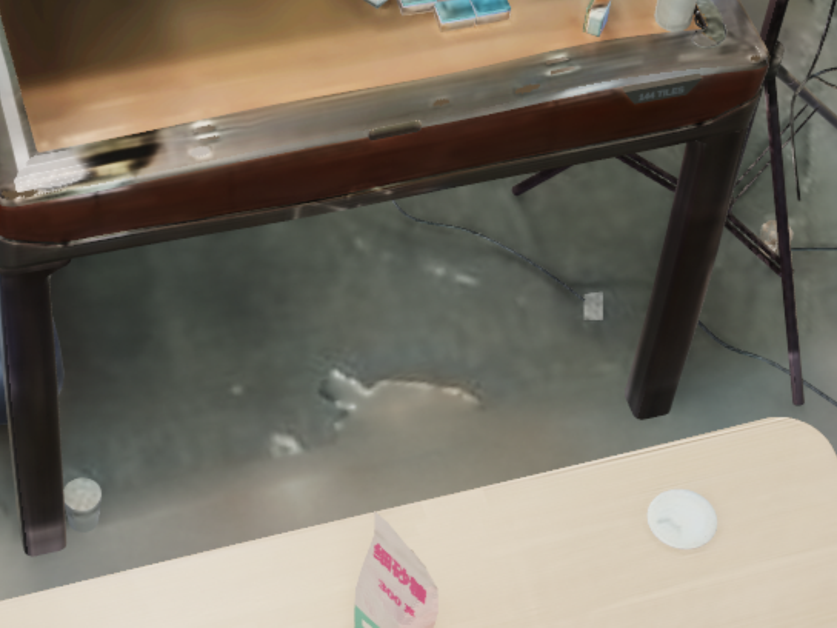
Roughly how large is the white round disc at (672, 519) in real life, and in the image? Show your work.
True size ≈ 7.6 cm
Endpoints: (647, 519), (716, 519)
Apparent size = 716 - 647 = 69 px
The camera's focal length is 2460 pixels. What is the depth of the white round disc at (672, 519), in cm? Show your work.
Distance from the camera = focal length * true size / apparent size = 2460 * 7.6 / 69 = 271.0 cm
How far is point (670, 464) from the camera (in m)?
2.703
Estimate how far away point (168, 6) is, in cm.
302.2
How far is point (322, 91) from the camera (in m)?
2.955
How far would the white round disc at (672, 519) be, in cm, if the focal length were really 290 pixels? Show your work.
Distance from the camera = focal length * true size / apparent size = 290 * 7.6 / 69 = 31.9 cm
